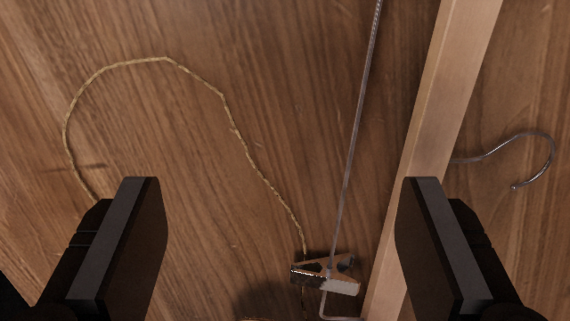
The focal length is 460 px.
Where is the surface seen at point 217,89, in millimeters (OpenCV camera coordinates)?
(-38, -40, 262)

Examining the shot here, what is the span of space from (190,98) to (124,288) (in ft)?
0.627

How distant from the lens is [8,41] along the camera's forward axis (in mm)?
246

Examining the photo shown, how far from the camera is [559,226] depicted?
328 mm

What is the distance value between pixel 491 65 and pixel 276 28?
12.1cm

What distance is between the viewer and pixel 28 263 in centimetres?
34.9

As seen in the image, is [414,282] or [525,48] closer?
[414,282]

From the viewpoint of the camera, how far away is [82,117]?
0.899 ft

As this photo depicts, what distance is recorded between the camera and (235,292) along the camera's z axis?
1.216 ft

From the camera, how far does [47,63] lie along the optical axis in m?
0.254

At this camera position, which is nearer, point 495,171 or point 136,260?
point 136,260

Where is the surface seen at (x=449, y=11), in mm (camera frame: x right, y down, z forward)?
(78, -71, 218)

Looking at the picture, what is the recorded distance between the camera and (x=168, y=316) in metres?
0.389

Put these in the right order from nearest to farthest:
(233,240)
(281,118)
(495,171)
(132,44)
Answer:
(132,44), (281,118), (495,171), (233,240)

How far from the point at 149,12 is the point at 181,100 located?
0.170 feet

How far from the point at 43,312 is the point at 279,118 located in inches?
8.26

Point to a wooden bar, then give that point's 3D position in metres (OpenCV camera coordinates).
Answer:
(431,142), at (0.084, -0.010, 0.263)

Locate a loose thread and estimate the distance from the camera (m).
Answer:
(249, 158), 0.288 m

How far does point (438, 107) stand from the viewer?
249mm
